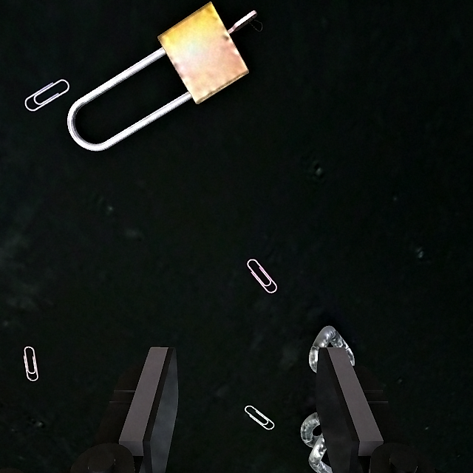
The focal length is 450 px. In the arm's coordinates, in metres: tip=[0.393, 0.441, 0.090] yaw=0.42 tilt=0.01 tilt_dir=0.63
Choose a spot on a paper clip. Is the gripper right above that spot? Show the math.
Paper clip: at (43, 90)
Spot straight below the gripper: (238, 218)
Offset right in the image ≈ -0.106 m
Offset up in the image ≈ 0.074 m
Image right, in the arm's axes = (cos(yaw), sin(yaw)) = (cos(0.42), sin(0.42)) = (0.913, 0.408)
Image up, in the arm's axes = (-sin(yaw), cos(yaw)) = (-0.408, 0.913)
Move = offset right × image right + offset up × image up = -0.106 × (0.913, 0.408) + 0.074 × (-0.408, 0.913) = (-0.127, 0.024) m
Goal = tip + move = (0.393, 0.441) + (-0.127, 0.024) = (0.266, 0.465) m
Distance to move = √((-0.127)² + 0.024²) = 0.129 m
Lined up (within 0.02 m)? 0.129 ≥ 0.02, so no
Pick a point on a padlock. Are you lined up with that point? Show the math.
Padlock: at (195, 37)
Spot straight below the gripper: (238, 218)
Offset right in the image ≈ -0.022 m
Offset up in the image ≈ 0.100 m
Image right, in the arm's axes = (cos(yaw), sin(yaw)) = (cos(0.42), sin(0.42)) = (0.913, 0.408)
Image up, in the arm's axes = (-sin(yaw), cos(yaw)) = (-0.408, 0.913)
Move = offset right × image right + offset up × image up = -0.022 × (0.913, 0.408) + 0.100 × (-0.408, 0.913) = (-0.061, 0.082) m
Goal = tip + move = (0.393, 0.441) + (-0.061, 0.082) = (0.332, 0.523) m
Distance to move = √((-0.061)² + 0.082²) = 0.102 m
Lined up (within 0.02 m)? 0.102 ≥ 0.02, so no
